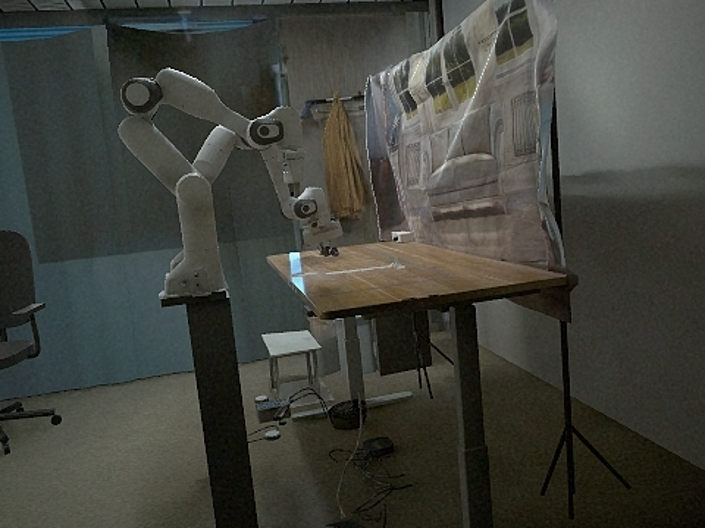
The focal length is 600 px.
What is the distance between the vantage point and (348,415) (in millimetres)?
2992

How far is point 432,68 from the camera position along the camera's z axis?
2.422 metres

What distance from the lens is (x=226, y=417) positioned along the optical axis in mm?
2010

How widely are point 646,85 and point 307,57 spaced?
2.448 metres

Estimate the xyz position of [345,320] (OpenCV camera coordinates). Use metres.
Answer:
(-0.034, 0.292, 3.113)

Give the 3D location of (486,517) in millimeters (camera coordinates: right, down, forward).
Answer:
(405, 764, 1816)

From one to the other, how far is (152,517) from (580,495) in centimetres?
161.5

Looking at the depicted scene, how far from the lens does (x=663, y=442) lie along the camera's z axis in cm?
247.6

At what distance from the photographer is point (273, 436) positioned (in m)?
2.160

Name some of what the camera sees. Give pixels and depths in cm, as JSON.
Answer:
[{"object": "white rectangular platform", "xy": [301, 338], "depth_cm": 354.8}]

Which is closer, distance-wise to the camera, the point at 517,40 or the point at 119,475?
the point at 517,40

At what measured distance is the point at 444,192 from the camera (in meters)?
2.493

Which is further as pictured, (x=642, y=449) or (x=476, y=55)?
(x=642, y=449)

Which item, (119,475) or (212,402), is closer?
(212,402)

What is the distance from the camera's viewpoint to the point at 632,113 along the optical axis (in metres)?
2.407

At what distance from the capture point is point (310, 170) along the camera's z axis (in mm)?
4238

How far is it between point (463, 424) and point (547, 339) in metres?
1.677

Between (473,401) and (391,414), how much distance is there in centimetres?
139.1
